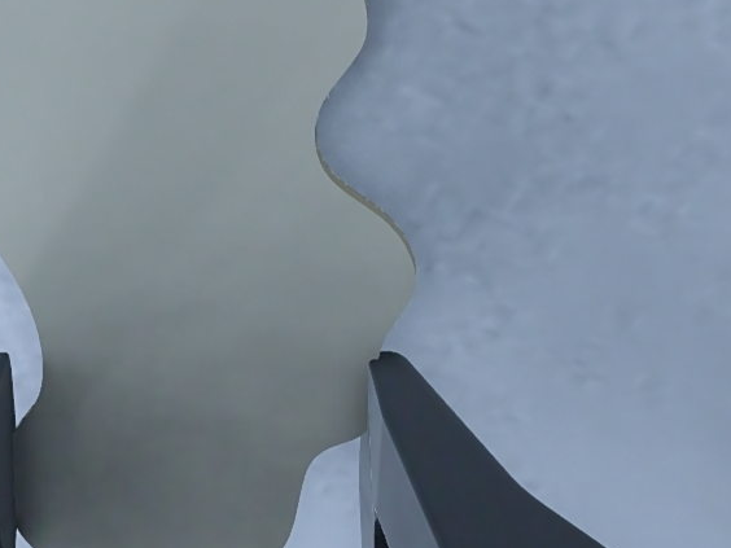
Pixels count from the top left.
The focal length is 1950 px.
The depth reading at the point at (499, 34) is one hundred sixty-nine millimetres.
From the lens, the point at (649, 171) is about one hundred seventy-six millimetres away.
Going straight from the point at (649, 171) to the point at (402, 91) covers twenty-three millimetres.
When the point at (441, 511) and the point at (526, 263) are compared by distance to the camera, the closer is the point at (441, 511).
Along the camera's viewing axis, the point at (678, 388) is one hundred ninety-two millimetres out.
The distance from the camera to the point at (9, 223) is one hundred fifty-eight millimetres.
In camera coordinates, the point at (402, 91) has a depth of one hundred seventy-three millimetres.
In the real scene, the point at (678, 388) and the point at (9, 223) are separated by seventy millimetres, point to point.
